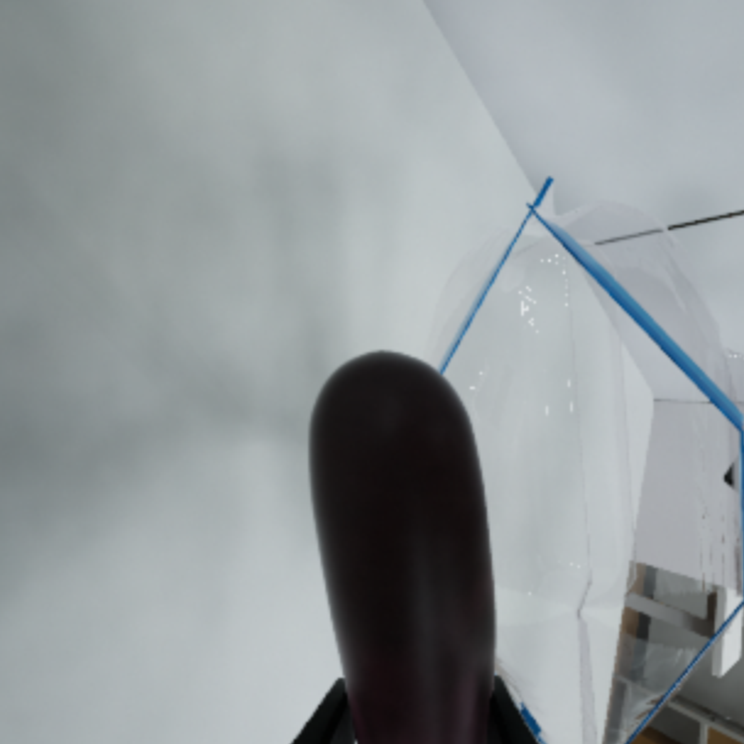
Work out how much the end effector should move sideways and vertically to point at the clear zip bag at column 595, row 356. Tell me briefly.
It needs 5.4 in to the right and 4.3 in up.
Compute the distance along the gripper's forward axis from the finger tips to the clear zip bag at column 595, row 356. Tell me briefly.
Estimated 8.5 in.
